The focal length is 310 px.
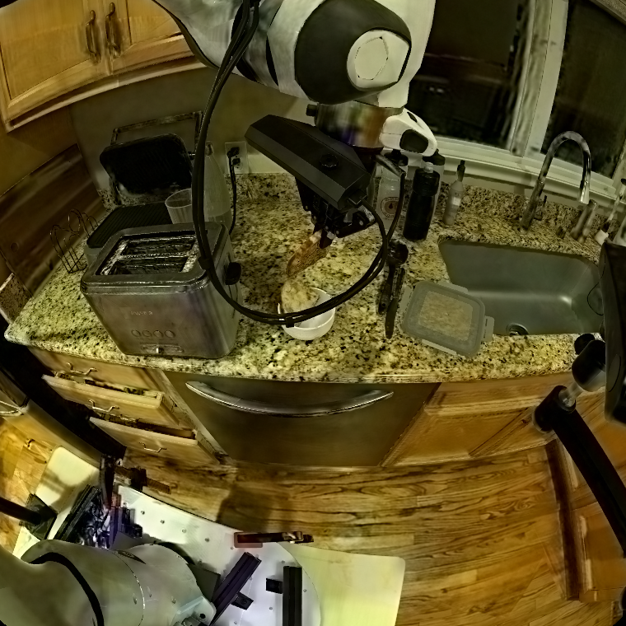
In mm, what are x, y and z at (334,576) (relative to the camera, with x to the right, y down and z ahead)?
(32, 388, 337)

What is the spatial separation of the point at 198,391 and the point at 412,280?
0.551 metres

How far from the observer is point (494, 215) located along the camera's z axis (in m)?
0.939

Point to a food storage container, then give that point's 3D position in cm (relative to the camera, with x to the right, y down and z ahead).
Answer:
(459,329), at (30.4, 3.8, 59.3)

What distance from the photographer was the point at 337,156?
9.35 inches

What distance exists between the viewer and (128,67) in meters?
0.397

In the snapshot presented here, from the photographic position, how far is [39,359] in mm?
684

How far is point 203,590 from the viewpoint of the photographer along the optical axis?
281mm

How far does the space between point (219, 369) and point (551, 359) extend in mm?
702

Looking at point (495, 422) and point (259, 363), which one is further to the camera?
point (495, 422)

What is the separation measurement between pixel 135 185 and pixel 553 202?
58.81 inches

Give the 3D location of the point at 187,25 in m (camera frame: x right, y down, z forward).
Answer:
(-0.101, -0.228, 0.154)

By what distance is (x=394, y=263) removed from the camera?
0.701 metres

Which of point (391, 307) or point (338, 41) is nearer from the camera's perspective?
point (338, 41)

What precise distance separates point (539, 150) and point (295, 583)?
1.397 meters

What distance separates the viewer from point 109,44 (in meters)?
0.334

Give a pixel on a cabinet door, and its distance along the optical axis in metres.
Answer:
(478, 427), 0.842 metres

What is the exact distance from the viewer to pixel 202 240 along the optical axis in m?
0.207

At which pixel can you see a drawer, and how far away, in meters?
[114,426], 0.933 meters

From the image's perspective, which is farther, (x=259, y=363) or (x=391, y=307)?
(x=391, y=307)
